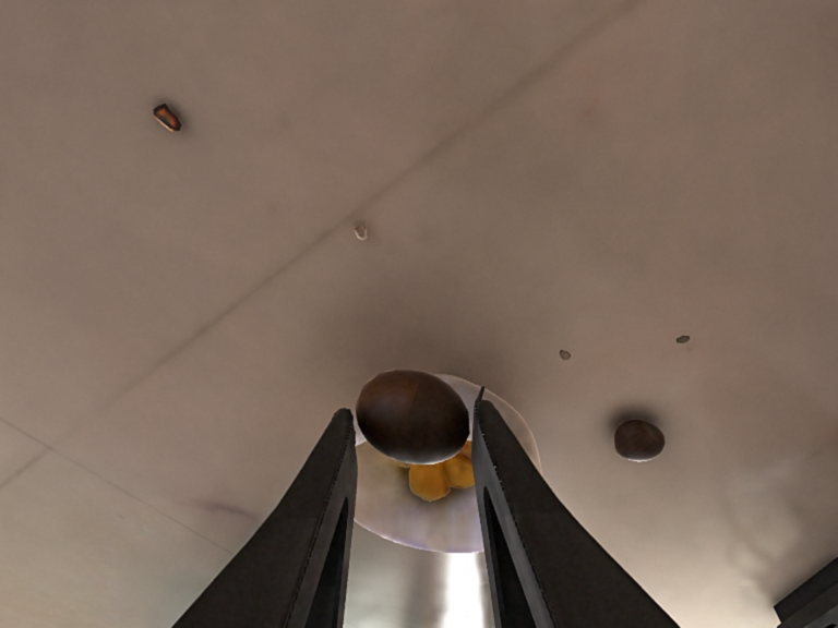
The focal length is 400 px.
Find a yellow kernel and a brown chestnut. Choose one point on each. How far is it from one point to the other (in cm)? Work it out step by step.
Yellow kernel: at (421, 485), depth ≈ 24.9 cm
Brown chestnut: at (433, 419), depth ≈ 9.3 cm
Gap in the image plane ≈ 8.2 cm
Depth gap = 24.9 − 9.3 = 15.6 cm
Distance = √(gap in the image plane² + depth gap²) = √(8.2² + 15.6²) = 17.6 cm
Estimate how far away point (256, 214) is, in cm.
20.4
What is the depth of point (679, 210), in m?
0.175
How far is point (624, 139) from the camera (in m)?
0.162
